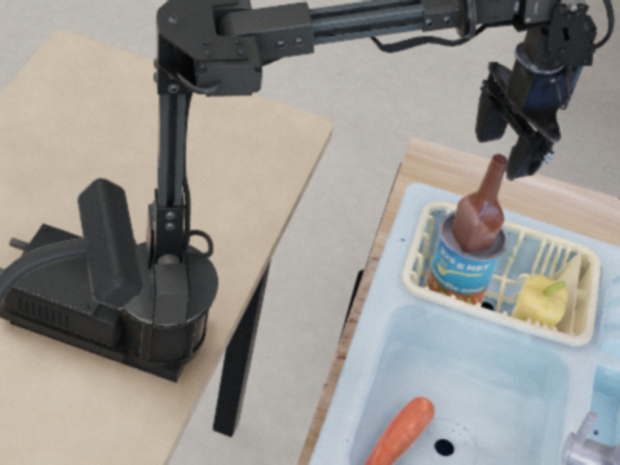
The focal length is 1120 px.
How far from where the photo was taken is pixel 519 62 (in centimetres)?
90.6

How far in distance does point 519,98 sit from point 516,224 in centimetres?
22.8

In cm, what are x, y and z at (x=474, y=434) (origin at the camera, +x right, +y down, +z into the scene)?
(15.1, 18.5, 103.4)

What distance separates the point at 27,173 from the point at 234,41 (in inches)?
19.88

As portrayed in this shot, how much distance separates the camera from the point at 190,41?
81.4cm

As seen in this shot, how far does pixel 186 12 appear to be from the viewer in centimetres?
83.7

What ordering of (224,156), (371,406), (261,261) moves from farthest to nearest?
(224,156) → (261,261) → (371,406)

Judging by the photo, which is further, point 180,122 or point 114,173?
point 114,173

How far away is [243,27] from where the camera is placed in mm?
835

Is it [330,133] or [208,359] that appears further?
[330,133]

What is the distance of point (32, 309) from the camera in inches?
42.18

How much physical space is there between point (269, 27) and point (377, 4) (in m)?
0.09

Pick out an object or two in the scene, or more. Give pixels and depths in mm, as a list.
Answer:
- gray faucet handle (566, 450): 914 mm
- yellow dish rack (576, 282): 1092 mm
- orange red carrot (404, 434): 990 mm
- brown bottle (475, 207): 1027 mm

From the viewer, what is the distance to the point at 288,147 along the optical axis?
4.397 feet

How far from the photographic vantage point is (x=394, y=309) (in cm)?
104.3

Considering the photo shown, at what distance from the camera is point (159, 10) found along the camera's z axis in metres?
0.83

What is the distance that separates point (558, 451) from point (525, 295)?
15.5cm

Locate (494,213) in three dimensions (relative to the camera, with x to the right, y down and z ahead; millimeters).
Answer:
(168, -17, 1029)
